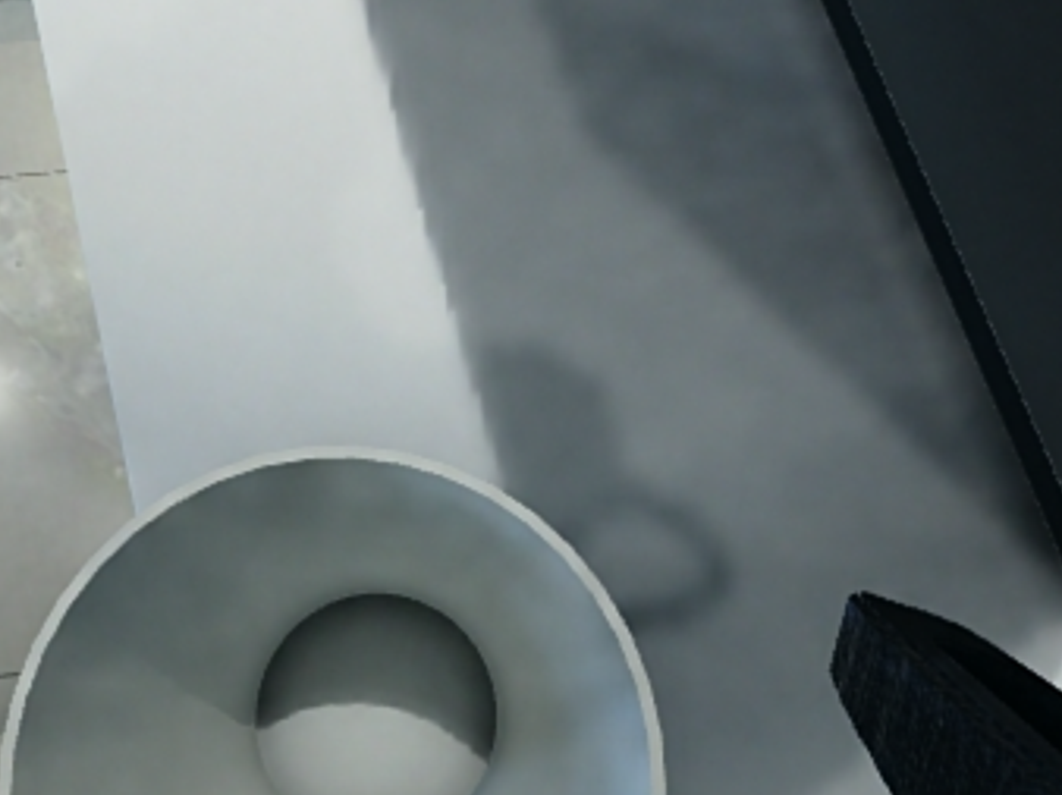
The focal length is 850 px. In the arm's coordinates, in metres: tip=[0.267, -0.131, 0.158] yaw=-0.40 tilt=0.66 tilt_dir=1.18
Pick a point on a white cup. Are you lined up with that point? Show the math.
White cup: at (428, 758)
Going straight down, the gripper lands at: (402, 649)
Offset right in the image ≈ 0.006 m
Offset up in the image ≈ -0.022 m
Image right, in the arm's axes = (cos(yaw), sin(yaw)) = (cos(-0.40), sin(-0.40)) = (0.921, -0.389)
Image up, in the arm's axes = (-sin(yaw), cos(yaw)) = (0.389, 0.921)
Move = offset right × image right + offset up × image up = 0.006 × (0.921, -0.389) + (-0.022) × (0.389, 0.921) = (-0.003, -0.023) m
Goal = tip + move = (0.267, -0.131) + (-0.003, -0.023) = (0.264, -0.154) m
Distance to move = √((-0.003)² + (-0.023)²) = 0.023 m
Lined up (within 0.02 m)? 0.023 ≥ 0.02, so no
